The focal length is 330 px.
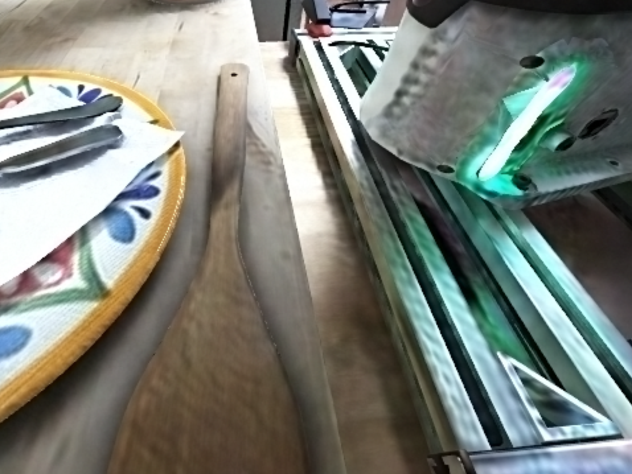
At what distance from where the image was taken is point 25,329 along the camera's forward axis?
0.11 m

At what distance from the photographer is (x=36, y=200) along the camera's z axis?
5.75 inches

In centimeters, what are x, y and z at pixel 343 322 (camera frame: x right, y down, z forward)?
(1.2, 5.3, 23.1)

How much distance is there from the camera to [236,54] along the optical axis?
0.971ft

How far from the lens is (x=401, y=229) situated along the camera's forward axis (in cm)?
25.2

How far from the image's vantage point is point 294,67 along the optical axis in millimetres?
421

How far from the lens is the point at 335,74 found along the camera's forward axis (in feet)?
1.16

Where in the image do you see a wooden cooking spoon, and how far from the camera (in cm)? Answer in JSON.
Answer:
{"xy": [183, 452], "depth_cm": 11.1}

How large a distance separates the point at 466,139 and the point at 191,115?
193 millimetres

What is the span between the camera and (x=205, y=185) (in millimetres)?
190

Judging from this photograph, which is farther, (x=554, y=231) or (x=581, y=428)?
(x=554, y=231)

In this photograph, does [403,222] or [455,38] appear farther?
[403,222]

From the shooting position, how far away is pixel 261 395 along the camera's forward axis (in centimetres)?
12.7

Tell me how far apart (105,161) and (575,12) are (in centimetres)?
25.6

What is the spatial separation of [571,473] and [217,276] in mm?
173

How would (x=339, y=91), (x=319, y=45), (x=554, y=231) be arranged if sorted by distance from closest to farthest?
(x=554, y=231), (x=339, y=91), (x=319, y=45)

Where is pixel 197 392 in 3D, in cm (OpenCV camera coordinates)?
(-4.6, 5.5, 12.1)

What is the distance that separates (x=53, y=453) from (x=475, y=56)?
10.65 inches
